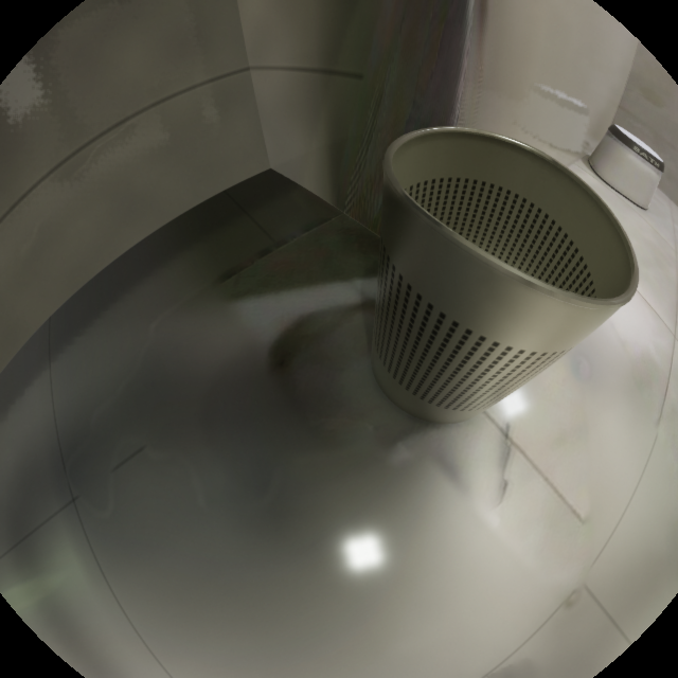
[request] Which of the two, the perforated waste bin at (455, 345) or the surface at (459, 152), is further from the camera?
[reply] the surface at (459, 152)
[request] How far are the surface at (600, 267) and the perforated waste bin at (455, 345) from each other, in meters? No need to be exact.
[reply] about 0.16 m
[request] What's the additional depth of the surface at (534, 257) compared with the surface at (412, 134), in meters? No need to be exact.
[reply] about 0.08 m
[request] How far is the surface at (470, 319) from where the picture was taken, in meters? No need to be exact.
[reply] about 0.16 m
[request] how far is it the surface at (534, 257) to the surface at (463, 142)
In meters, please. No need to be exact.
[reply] about 0.15 m
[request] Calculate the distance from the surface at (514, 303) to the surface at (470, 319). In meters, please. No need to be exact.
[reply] about 0.03 m
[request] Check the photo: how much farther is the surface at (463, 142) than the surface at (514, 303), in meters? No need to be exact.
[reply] about 0.08 m
